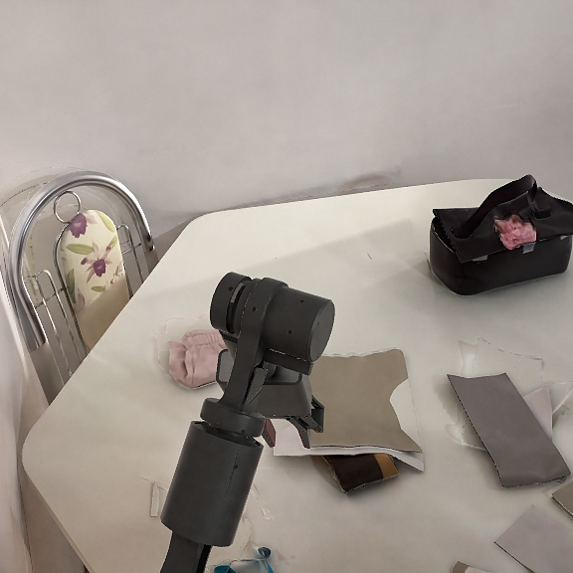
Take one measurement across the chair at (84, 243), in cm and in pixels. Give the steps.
Real size ≈ 35.8 cm
Opposite edges: (19, 328), (127, 188)
Apparent size = sqrt((127 - 19)^2 + (328 - 188)^2) = 177 px
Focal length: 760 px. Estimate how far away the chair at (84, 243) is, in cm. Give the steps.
Depth = focal length * real size / apparent size = 760 * 35.8 / 177 = 153.7 cm
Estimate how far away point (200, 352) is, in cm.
128.7
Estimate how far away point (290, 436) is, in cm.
116.5
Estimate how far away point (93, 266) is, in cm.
154.1
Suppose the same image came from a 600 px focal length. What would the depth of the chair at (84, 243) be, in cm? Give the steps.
Depth = focal length * real size / apparent size = 600 * 35.8 / 177 = 121.4 cm
